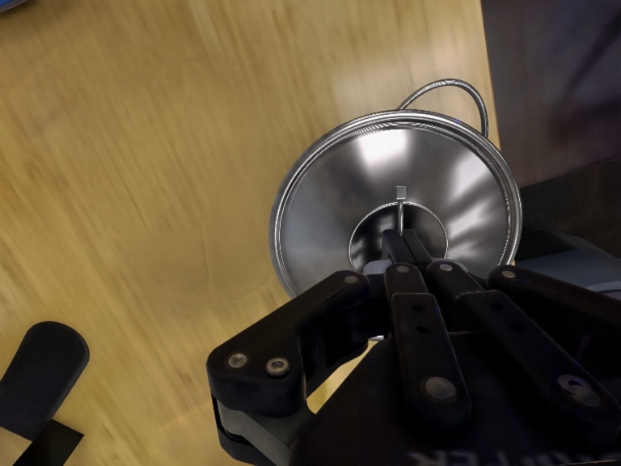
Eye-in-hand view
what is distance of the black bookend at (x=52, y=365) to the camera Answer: 304 millimeters
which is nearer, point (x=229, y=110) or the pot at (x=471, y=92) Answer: The pot at (x=471, y=92)
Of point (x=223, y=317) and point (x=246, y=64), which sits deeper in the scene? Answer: Point (x=223, y=317)
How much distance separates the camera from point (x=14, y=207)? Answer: 253 millimeters
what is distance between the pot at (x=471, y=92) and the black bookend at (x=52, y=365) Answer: 366 millimeters
